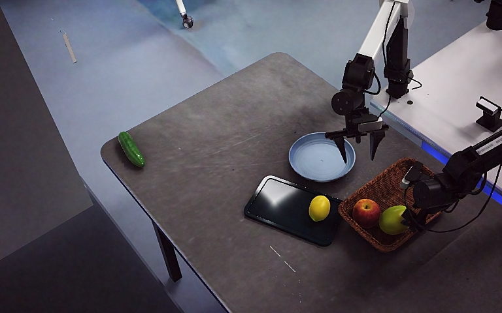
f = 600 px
Prompt: What does the yellow lemon measure across?
Response: About 0.2 ft across.

